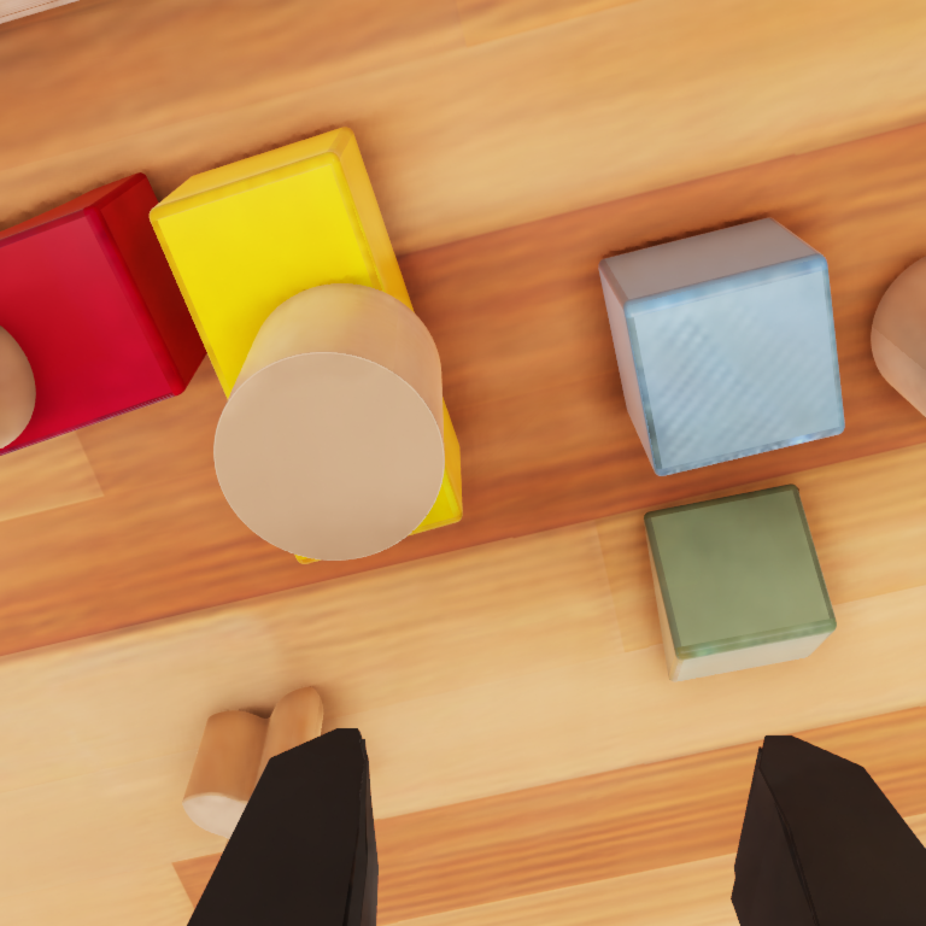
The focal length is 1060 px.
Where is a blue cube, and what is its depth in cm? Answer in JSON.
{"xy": [739, 359], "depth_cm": 15.9}
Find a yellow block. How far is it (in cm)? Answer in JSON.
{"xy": [267, 250], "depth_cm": 15.0}
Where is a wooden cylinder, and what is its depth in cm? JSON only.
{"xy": [317, 429], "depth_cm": 12.9}
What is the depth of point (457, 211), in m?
0.18
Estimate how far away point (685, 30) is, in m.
0.17
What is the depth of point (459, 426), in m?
0.19
